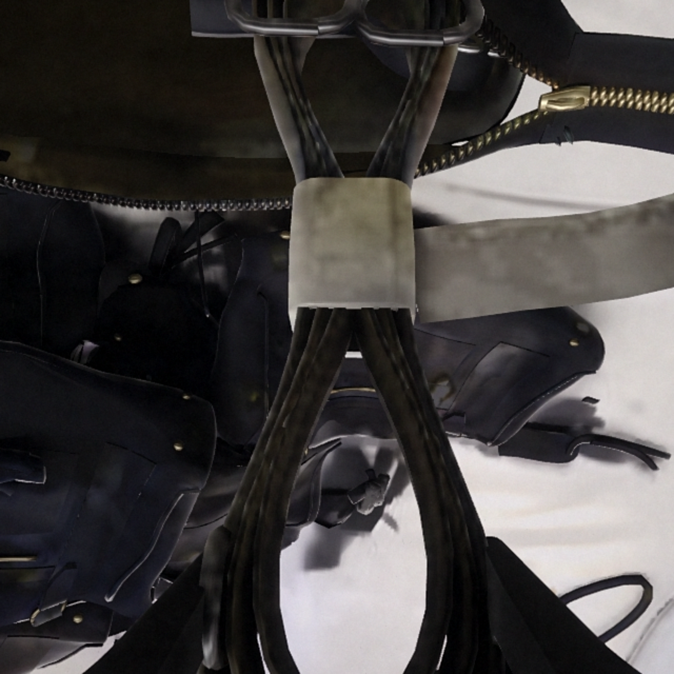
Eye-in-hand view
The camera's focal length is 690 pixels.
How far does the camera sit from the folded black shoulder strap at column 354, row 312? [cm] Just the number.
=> 12
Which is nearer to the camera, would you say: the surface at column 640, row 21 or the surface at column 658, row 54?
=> surface at column 658, row 54
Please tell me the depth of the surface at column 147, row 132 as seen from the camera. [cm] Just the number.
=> 31
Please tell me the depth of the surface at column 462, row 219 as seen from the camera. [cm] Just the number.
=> 53
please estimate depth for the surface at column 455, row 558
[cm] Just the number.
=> 10
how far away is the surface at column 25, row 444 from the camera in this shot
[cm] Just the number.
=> 45
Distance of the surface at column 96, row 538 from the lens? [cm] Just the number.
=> 52
